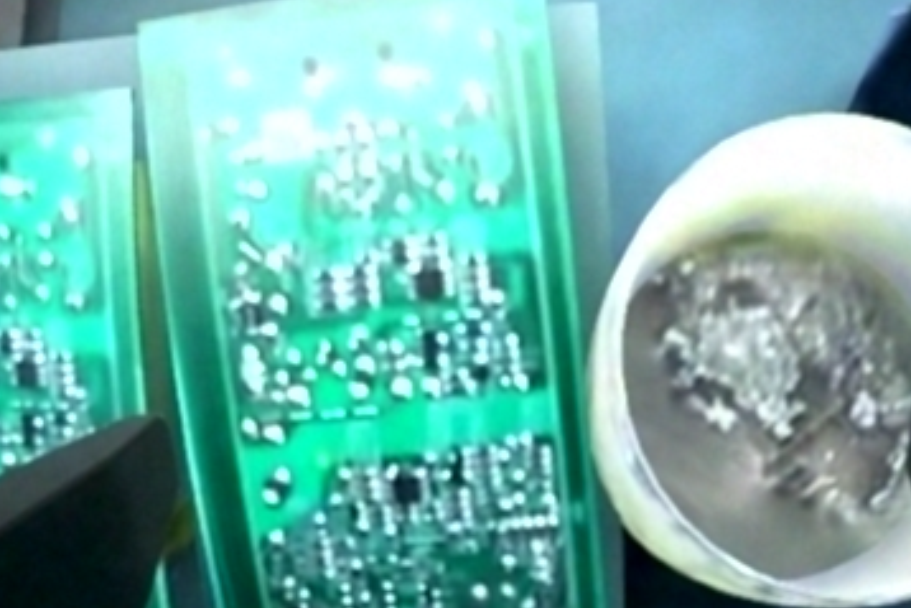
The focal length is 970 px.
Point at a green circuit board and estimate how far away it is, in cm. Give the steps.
Position in the image: (334, 471)
Edge pixels: (183, 418), (585, 373)
Size in the image = √((585 - 183)² + (418 - 373)²) = 405 px
Actual size ≈ 8.4 cm
Distance from the camera = focal length · actual size / size in the image = 970 · 8.4 / 405 = 20.1 cm
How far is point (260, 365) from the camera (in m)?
0.191
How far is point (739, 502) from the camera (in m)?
0.224
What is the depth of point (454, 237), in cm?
18.8
